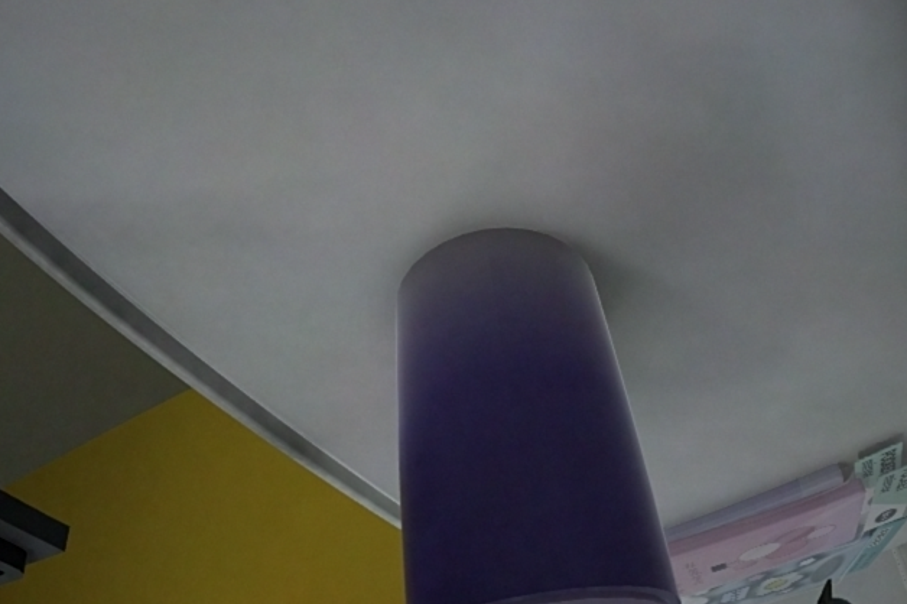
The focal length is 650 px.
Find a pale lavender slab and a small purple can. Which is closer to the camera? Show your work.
Pale lavender slab: pixel (819, 486), depth ≈ 27.3 cm
Small purple can: pixel (553, 483), depth ≈ 10.7 cm
Comparison: 10.7 < 27.3
Closer: small purple can
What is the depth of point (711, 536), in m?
0.29
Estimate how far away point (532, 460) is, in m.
0.11
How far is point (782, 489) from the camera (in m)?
0.28
